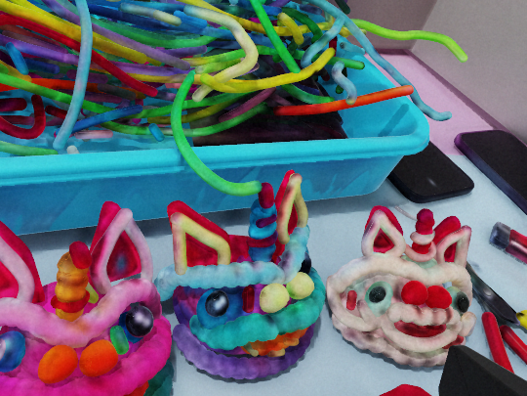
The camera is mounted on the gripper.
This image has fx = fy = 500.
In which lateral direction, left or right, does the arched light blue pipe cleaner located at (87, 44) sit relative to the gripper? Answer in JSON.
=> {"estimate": "left"}
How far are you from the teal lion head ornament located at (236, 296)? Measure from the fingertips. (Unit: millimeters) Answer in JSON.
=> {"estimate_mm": 154}
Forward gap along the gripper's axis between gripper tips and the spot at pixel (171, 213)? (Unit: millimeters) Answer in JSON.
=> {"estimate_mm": 147}
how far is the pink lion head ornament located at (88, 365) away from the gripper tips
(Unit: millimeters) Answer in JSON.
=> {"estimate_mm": 119}
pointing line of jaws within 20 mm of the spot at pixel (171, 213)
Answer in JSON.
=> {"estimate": false}
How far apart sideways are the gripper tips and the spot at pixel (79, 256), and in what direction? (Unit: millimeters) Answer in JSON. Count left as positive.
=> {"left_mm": 53}
